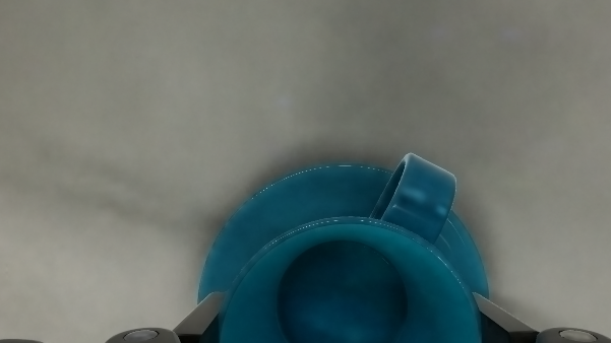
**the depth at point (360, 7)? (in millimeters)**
approximately 163 millimeters

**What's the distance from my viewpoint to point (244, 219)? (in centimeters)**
approximately 15.1 centimeters

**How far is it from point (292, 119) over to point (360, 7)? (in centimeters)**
approximately 4.7 centimeters

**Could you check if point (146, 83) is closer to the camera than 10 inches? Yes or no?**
yes

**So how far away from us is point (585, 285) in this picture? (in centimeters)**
approximately 15.6 centimeters

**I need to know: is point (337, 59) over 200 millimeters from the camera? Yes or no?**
no

